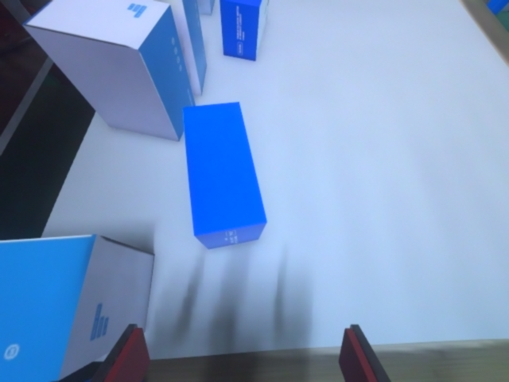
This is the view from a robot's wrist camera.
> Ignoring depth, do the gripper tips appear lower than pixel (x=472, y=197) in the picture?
Yep.
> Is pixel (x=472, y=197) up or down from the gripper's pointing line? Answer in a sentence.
To aim directly at pixel (x=472, y=197), the end effector must shift, in its own frame, down.
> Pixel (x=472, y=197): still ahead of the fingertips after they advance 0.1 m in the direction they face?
Yep.
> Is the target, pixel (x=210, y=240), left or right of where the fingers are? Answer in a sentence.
For alignment with pixel (x=210, y=240), the direction of travel is left.
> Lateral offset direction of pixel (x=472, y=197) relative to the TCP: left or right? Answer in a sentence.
For alignment with pixel (x=472, y=197), the direction of travel is right.
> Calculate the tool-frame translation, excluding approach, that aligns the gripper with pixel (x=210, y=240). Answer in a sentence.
To center pixel (x=210, y=240) on the tool axis, the gripper moves 0.044 m left and 0.025 m down.
